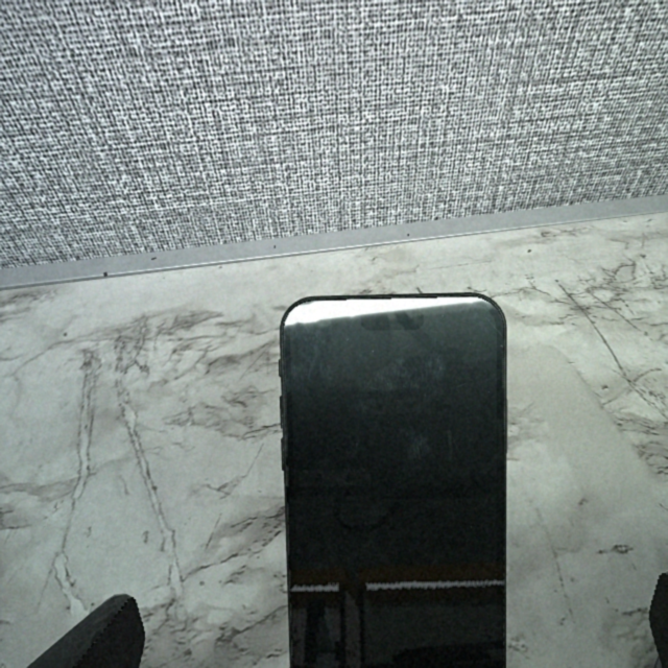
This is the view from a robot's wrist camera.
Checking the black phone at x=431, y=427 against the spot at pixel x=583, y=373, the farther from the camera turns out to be the spot at pixel x=583, y=373.
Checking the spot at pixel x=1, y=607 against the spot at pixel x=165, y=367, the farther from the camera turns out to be the spot at pixel x=165, y=367.
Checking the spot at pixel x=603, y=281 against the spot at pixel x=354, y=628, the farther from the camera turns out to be the spot at pixel x=603, y=281.
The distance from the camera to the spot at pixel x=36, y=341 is 36.7 cm.
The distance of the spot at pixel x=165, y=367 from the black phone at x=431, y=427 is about 25.1 cm.
